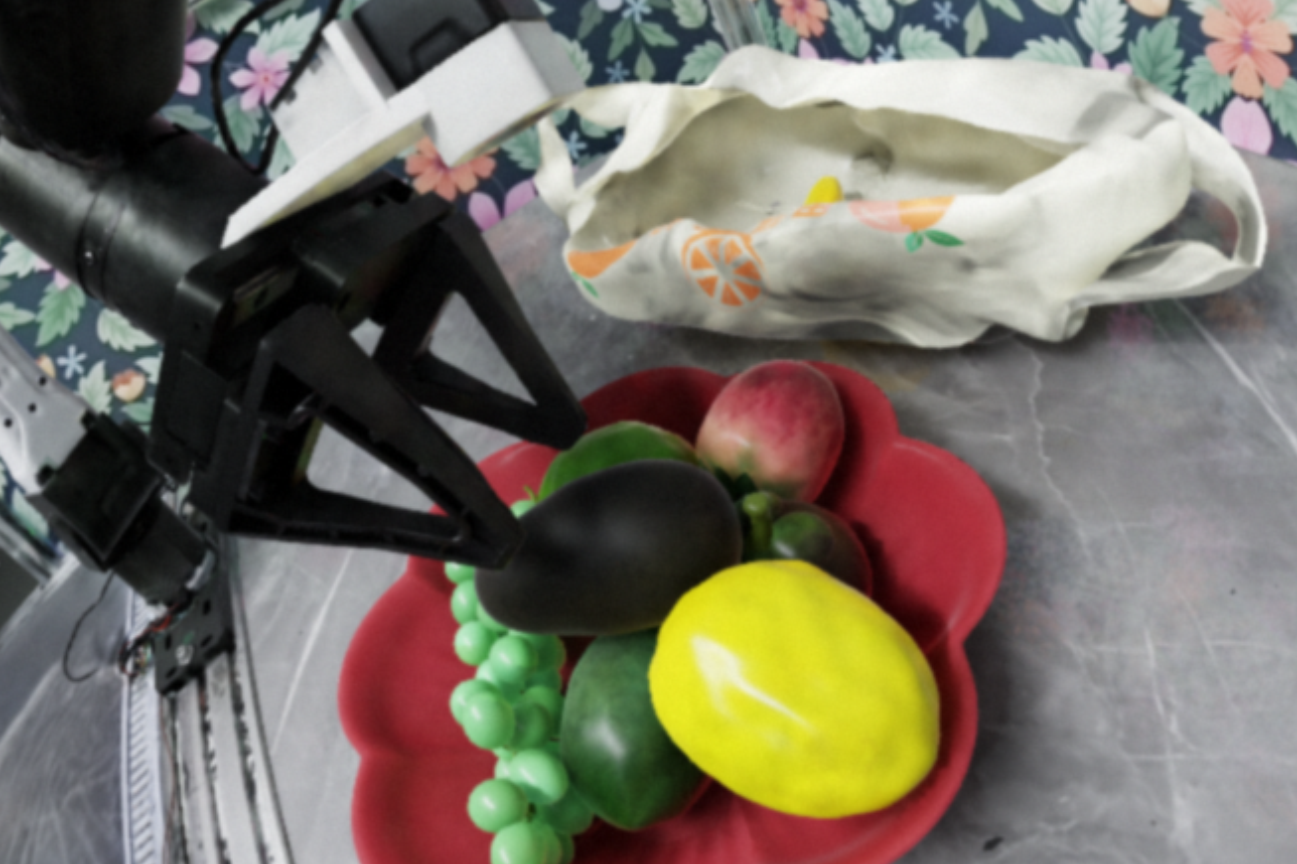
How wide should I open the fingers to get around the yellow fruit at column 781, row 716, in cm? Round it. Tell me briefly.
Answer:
roughly 8cm
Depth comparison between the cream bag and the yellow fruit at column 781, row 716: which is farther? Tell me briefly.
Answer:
The cream bag, it's more distant.
